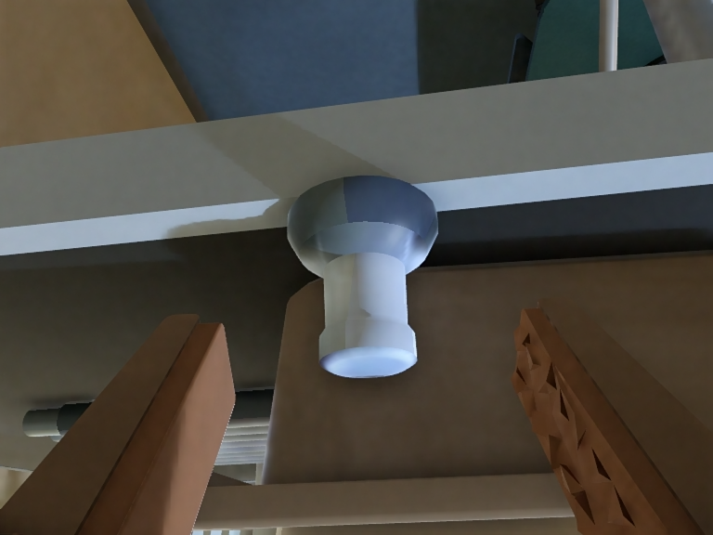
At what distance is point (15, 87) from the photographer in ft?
1.836

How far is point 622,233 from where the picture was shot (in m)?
0.127

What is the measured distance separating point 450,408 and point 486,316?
0.079 feet

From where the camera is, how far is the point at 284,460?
0.117m

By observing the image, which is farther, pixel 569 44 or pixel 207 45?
pixel 207 45

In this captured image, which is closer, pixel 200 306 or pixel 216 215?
pixel 216 215

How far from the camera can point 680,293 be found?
4.86 inches

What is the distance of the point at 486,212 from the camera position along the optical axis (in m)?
0.117

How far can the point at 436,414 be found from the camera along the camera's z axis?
11.3 centimetres

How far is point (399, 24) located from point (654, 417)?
100.2 cm

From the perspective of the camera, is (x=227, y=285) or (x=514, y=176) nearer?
(x=514, y=176)

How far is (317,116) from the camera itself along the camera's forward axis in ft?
0.386

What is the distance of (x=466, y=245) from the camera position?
130 millimetres

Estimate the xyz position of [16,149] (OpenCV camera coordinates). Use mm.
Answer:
(-83, -29, 126)

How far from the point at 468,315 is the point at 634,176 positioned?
0.046 metres

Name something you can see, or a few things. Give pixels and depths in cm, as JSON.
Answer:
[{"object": "flanged cylinder", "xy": [369, 280], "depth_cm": 10.2}]

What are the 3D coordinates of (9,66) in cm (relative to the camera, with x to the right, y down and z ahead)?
(-36.9, -21.4, 55.4)

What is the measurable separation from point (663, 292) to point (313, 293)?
0.085 m
